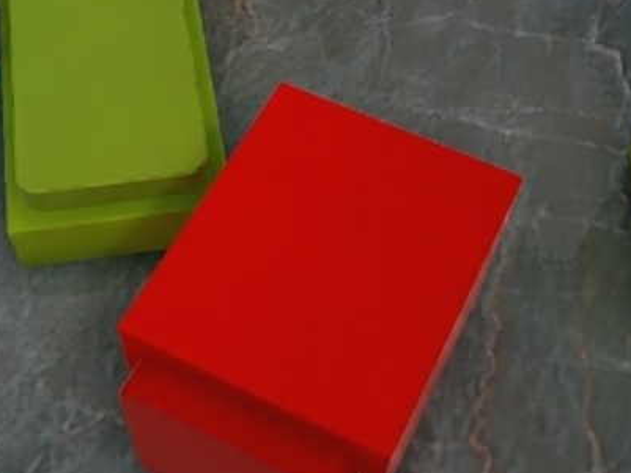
Input: Point x=353, y=52 is how far from the camera, in cm? No need to be exact.
Output: Around 17 centimetres
Input: Which is further off, point x=10, y=313 or point x=265, y=395?
Output: Point x=10, y=313
Input: Distance of the red toy brick at pixel x=260, y=346 from the lens, in cm? No need to be exact.
Output: Around 10 centimetres
Input: distance from camera to point x=328, y=16, in cm? No need to be exact.
Output: Around 17 centimetres
Input: is point x=559, y=429 nearer to camera compared to point x=230, y=57
Output: Yes
